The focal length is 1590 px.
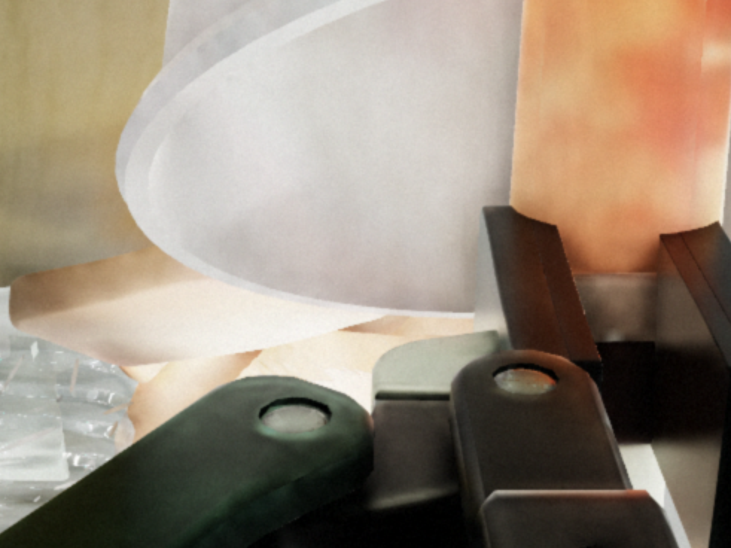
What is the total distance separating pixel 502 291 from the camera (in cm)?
14.7

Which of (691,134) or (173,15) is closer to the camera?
(173,15)

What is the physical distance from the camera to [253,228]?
0.16 meters

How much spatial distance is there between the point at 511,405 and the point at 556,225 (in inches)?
1.67

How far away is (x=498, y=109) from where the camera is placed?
0.18 meters

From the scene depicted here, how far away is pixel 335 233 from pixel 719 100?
0.139ft

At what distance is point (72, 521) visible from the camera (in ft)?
0.34

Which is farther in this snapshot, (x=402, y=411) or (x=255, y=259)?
(x=255, y=259)

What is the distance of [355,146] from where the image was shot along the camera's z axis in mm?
174

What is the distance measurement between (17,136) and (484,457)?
303 millimetres

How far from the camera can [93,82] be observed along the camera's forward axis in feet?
1.22

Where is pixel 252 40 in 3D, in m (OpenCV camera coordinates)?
(-0.008, -0.016, 0.110)

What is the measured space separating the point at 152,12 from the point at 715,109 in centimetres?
20.0

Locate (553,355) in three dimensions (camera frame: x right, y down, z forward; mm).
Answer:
(15, 7, 129)

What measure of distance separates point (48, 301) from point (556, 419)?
1.033ft

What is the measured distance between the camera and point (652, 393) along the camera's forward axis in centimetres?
16.2

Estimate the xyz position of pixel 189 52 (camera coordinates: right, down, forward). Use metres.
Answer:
(-0.013, -0.016, 0.115)

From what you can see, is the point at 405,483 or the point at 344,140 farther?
the point at 344,140

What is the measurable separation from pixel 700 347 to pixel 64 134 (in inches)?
10.95

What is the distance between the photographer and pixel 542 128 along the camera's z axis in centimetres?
16.0

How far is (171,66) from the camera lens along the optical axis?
0.12m
